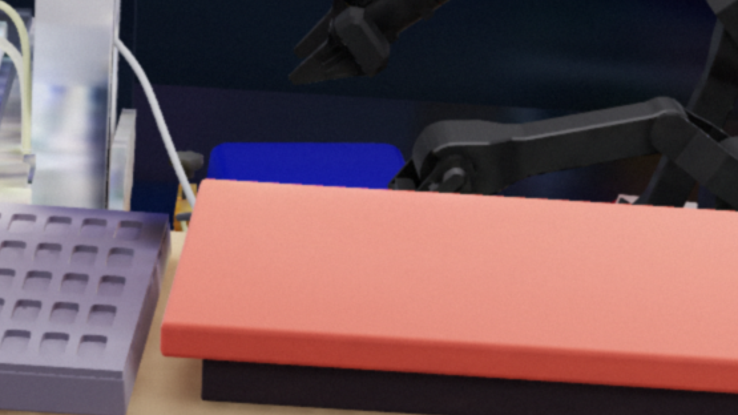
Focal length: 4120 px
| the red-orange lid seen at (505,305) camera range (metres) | 2.7 |
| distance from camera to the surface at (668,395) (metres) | 2.7 |
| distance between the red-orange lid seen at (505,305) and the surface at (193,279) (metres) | 0.2 |
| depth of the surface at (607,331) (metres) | 2.7 |
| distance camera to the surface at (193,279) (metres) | 2.7 |
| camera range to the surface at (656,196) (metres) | 4.0 |
